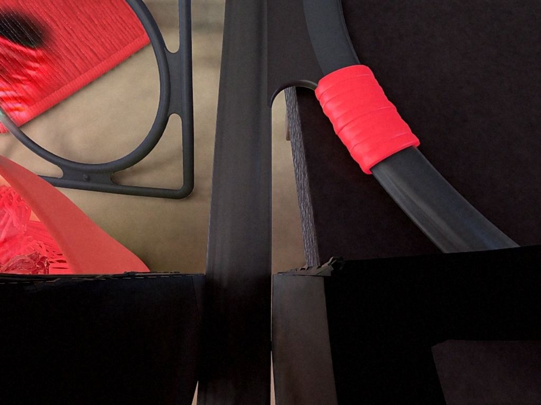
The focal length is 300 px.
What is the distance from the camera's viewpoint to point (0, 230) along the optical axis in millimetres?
290

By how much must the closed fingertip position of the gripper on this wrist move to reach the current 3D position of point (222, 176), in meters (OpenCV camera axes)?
(-0.005, -0.024, 0.002)

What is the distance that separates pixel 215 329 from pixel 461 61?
4.75 inches

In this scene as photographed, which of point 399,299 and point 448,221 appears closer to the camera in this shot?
point 399,299

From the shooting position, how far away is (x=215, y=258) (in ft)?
0.241

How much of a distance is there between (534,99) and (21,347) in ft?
0.471

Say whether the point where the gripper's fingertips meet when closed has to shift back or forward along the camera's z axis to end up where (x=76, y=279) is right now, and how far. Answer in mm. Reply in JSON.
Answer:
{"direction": "back", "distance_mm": 52}

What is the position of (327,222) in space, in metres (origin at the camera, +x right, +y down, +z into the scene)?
(0.017, 0.006, 0.087)

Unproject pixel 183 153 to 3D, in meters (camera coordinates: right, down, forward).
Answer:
(-0.122, -0.069, 0.418)

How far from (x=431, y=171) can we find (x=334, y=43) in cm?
5.1

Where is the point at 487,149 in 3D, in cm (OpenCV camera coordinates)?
(7.0, -1.7, 9.6)

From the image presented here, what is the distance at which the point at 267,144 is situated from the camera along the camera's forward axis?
8.5cm

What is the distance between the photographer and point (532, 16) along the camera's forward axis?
11.5 centimetres

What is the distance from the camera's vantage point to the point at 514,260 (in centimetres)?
1.7

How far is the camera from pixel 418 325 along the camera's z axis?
0.022m

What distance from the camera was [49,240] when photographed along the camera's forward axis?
1.120ft

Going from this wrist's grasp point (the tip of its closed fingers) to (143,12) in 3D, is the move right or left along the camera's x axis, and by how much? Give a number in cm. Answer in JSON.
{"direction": "left", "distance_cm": 14.2}

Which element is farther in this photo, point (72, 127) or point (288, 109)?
point (72, 127)

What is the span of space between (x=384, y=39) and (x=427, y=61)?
17 mm

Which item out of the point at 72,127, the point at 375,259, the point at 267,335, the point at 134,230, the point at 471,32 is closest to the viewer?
the point at 375,259

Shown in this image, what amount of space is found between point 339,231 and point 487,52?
0.295ft

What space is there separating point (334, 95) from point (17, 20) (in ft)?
2.067

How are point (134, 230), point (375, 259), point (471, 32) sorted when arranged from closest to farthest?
point (375, 259) → point (471, 32) → point (134, 230)

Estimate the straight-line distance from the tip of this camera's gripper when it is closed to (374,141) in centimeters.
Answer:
5.1

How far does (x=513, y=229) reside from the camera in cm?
8.8

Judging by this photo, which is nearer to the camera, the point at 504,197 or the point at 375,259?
the point at 375,259

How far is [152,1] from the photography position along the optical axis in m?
0.569
